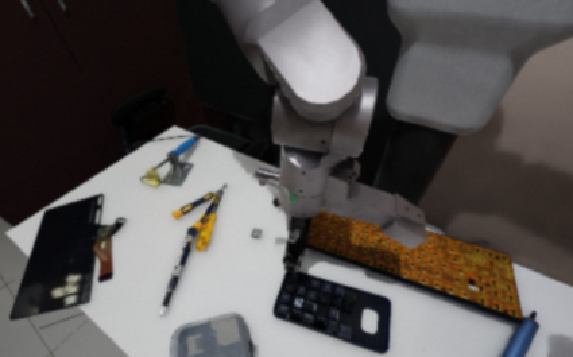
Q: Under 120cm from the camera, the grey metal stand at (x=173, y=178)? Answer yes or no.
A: Yes.
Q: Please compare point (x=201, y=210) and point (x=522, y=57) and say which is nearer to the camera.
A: point (x=522, y=57)
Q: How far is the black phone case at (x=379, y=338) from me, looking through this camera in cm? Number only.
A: 36.1
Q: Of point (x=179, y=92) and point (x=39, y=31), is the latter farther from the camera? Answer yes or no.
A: No.
